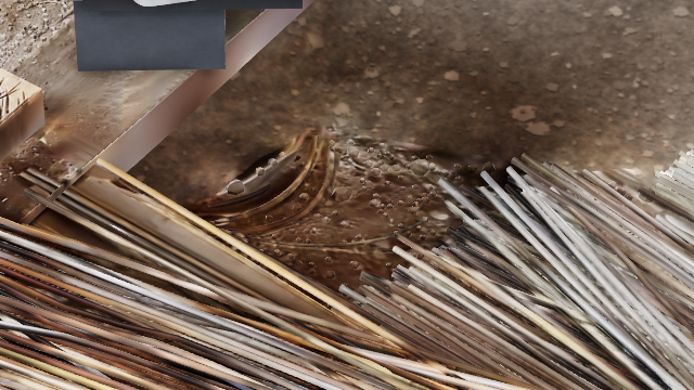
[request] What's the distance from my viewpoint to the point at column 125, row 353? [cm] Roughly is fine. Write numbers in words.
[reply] two hundred thirty-two centimetres
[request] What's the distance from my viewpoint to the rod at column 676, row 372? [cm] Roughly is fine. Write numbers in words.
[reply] two hundred thirty-nine centimetres
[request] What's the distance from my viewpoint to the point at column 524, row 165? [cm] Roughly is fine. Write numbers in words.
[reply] two hundred fifty-eight centimetres
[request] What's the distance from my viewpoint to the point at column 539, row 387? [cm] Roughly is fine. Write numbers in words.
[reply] two hundred forty-one centimetres
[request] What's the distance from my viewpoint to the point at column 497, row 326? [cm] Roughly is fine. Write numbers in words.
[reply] two hundred forty-five centimetres
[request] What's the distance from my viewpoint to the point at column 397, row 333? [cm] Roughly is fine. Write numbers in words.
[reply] two hundred forty-one centimetres
